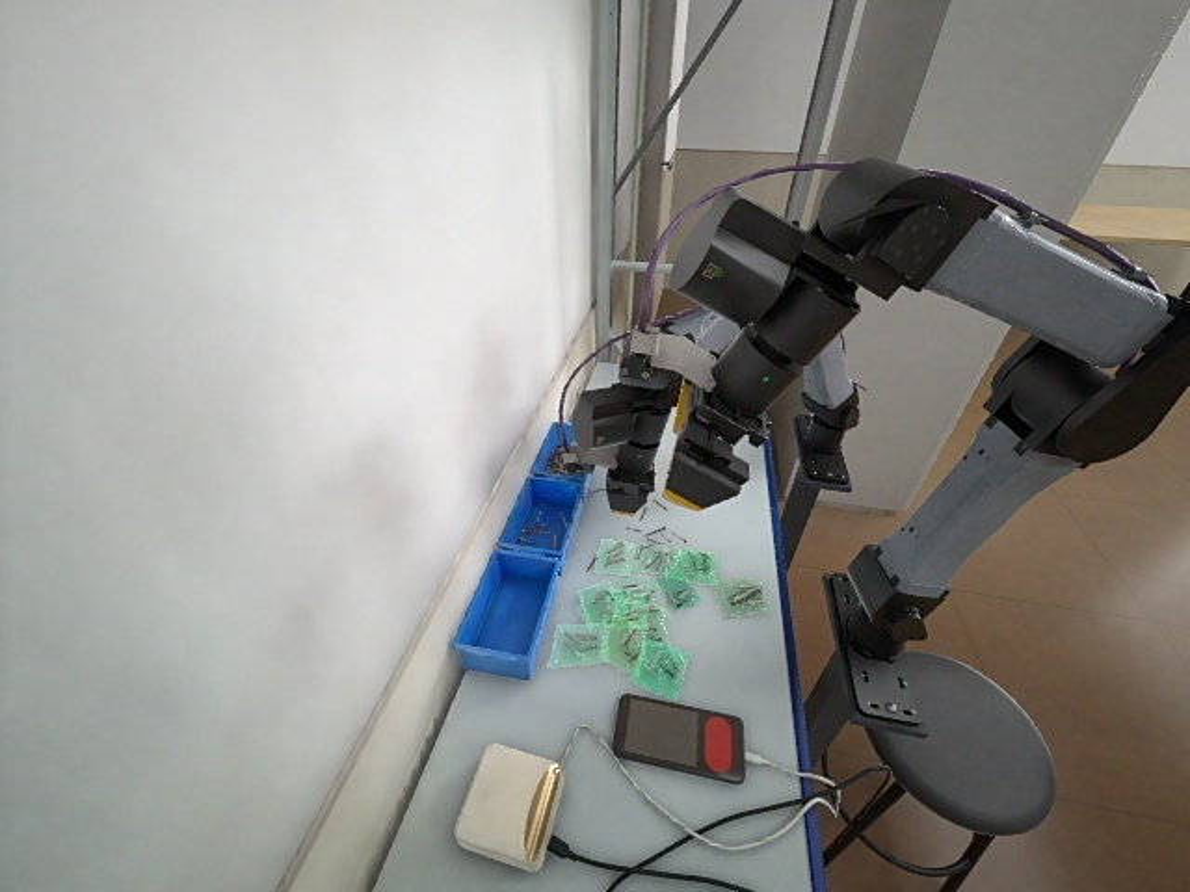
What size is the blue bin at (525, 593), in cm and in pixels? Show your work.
Physical size ≈ 15.7 cm
Opposite edges: (488, 672), (523, 552)
Size in the image = √((523 − 488)² + (672 − 552)²) = 125 px
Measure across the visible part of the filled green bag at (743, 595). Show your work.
Physical size ≈ 6.5 cm
Opposite edges: (718, 598), (763, 593)
Size in the image = √((763 − 718)² + (598 − 593)²) = 45 px
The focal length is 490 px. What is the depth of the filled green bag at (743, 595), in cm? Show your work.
Depth = focal length × physical size ÷ size in the image = 490 × 6.5 ÷ 45 = 70.8 cm
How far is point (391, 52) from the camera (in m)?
0.354
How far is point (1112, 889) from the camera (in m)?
1.063
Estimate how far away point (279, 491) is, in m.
0.307
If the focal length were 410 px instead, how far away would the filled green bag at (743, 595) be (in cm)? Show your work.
Depth = focal length × physical size ÷ size in the image = 410 × 6.5 ÷ 45 = 59.2 cm
